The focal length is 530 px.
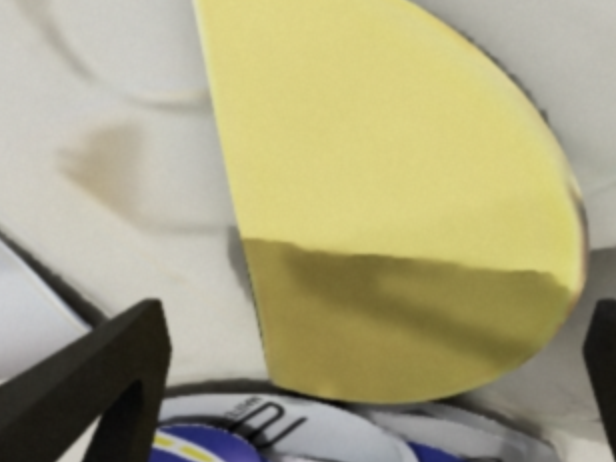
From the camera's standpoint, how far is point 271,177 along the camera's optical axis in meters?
0.097

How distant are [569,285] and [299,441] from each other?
0.415 feet

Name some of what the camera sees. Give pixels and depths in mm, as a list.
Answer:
- folded yellow half-round sticker (389, 215): 95 mm

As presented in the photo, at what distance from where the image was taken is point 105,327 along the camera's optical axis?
0.087 meters

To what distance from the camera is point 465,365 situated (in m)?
0.121

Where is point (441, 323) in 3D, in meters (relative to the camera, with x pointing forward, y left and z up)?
(0.113, -0.030, -0.019)

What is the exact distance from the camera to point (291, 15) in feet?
0.243

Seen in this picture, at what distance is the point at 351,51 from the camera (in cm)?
7.5

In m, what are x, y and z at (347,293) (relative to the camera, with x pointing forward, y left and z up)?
(0.115, -0.010, -0.013)

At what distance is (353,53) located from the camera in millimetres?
75

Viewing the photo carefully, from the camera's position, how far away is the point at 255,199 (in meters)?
0.103

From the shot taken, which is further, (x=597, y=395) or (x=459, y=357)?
(x=459, y=357)

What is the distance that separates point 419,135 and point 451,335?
5.2 centimetres

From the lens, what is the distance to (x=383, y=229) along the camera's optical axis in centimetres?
9.8

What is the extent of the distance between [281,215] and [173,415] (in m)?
0.110

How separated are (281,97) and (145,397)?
0.056 m
